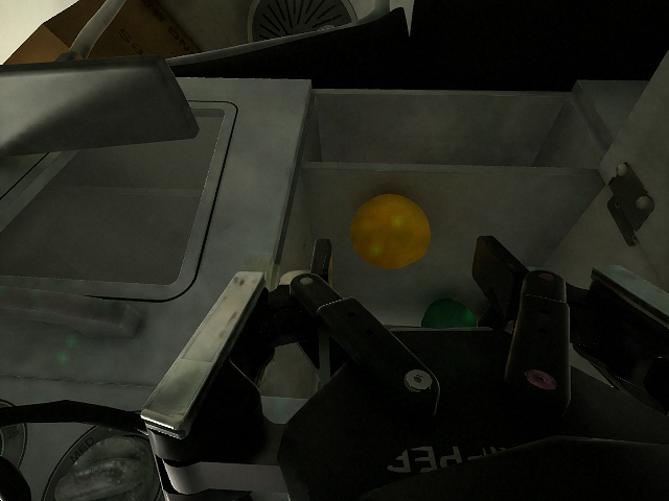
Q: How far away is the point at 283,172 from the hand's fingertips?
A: About 0.128 m
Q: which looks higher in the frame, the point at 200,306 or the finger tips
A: The finger tips
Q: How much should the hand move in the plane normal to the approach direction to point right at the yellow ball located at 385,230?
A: 0.005 m right; 0.028 m down
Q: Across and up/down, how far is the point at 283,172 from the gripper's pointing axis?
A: 0.071 m left; 0.012 m up
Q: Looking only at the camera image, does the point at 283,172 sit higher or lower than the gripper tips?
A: Higher
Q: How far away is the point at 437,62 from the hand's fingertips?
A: About 0.298 m
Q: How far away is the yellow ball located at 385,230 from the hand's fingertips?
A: About 0.096 m
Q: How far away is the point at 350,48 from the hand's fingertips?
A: About 0.285 m
